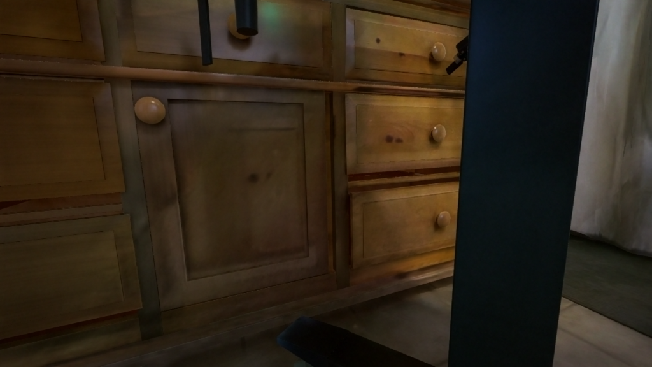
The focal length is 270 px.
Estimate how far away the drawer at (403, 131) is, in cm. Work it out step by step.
Real span: about 18.7 cm
Edges: (403, 96), (403, 170)
Apparent span = 170 - 96 = 74 px
Distance = focal length * real span / apparent span = 270 * 18.7 / 74 = 68.2 cm
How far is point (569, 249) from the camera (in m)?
1.090
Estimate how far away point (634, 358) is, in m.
0.561
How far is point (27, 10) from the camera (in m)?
0.400
